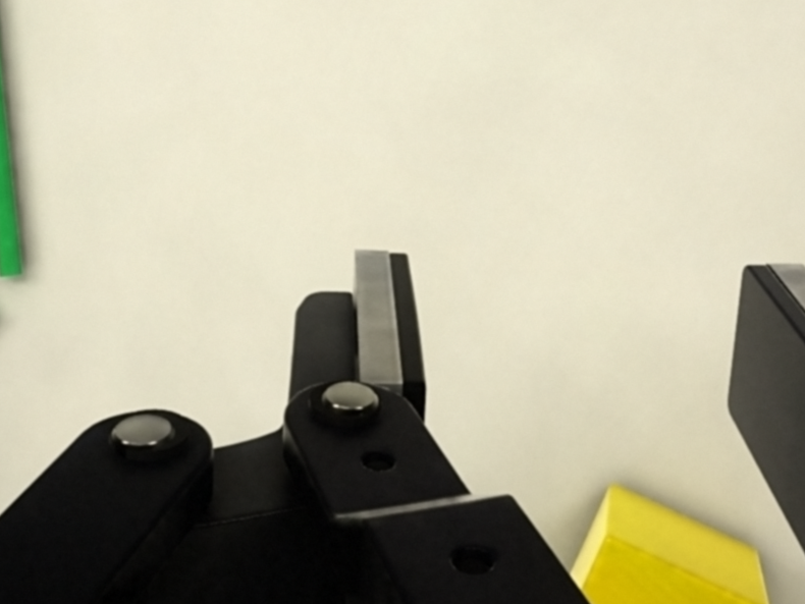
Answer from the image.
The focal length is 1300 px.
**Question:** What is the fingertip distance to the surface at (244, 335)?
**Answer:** I estimate 281 millimetres.

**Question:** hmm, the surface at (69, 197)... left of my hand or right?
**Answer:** Looks like left.

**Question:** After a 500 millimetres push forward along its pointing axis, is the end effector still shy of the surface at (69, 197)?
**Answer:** No

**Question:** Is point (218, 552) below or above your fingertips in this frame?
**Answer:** In the frame, point (218, 552) is below the fingertips.

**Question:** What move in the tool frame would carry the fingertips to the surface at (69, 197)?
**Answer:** You'd move 123 millimetres left, 80 millimetres down and 271 millimetres forward.

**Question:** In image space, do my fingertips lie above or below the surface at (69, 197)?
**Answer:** The fingertips appear below the surface at (69, 197) in the picture.

